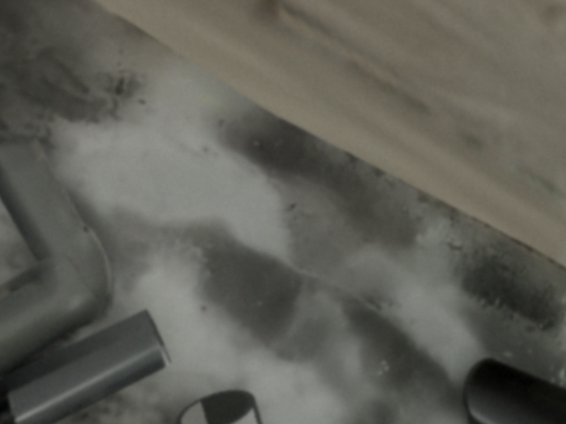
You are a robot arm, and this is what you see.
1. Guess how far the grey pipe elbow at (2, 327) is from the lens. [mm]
144
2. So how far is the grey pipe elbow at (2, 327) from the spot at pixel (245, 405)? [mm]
99
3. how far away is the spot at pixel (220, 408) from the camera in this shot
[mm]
193
